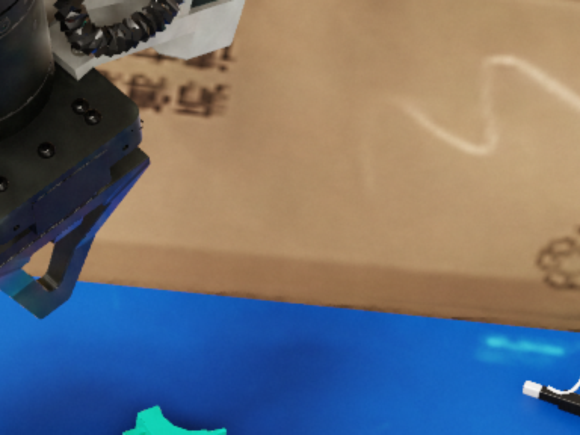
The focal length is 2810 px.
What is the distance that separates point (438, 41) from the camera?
1.05m

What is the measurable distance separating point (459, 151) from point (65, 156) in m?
0.26

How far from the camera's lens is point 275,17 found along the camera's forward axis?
104.7 centimetres

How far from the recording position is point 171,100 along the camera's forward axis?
1076mm

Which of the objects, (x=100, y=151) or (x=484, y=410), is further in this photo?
(x=484, y=410)

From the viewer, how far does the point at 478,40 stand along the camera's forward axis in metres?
1.05

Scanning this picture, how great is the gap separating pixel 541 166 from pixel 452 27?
0.271 ft

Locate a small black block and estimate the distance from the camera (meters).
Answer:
(547, 393), 1.117 meters

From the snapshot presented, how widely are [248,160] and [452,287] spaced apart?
11.0cm

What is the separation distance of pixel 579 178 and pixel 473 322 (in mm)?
81

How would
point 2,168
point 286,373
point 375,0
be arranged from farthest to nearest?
point 286,373 → point 375,0 → point 2,168

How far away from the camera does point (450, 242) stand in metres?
1.13

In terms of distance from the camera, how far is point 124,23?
89.5cm

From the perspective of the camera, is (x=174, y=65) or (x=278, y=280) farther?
(x=278, y=280)

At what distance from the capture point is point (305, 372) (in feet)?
3.65

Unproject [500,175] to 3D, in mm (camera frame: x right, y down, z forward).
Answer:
(83, -16, 1106)

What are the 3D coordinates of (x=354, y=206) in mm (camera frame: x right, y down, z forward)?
(25, -4, 1116)

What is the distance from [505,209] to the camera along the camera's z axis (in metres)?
1.12
